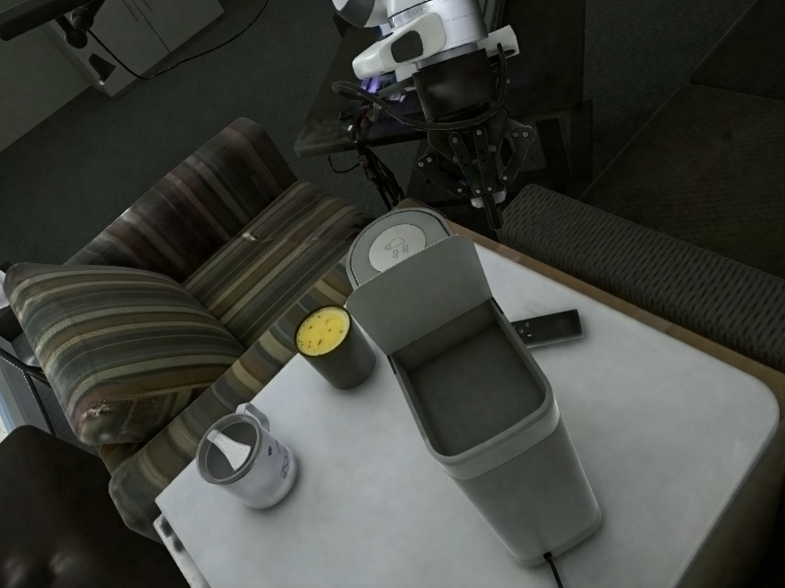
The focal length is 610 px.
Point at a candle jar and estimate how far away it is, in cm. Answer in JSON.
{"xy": [313, 335], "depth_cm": 86.2}
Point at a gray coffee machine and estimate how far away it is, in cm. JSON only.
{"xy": [542, 509], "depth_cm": 56.9}
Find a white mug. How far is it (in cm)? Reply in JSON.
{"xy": [270, 478], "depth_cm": 78.8}
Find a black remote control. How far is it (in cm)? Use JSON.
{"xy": [542, 327], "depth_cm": 83.5}
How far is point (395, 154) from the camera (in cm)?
238.8
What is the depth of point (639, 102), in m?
2.095
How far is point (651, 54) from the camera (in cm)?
224.1
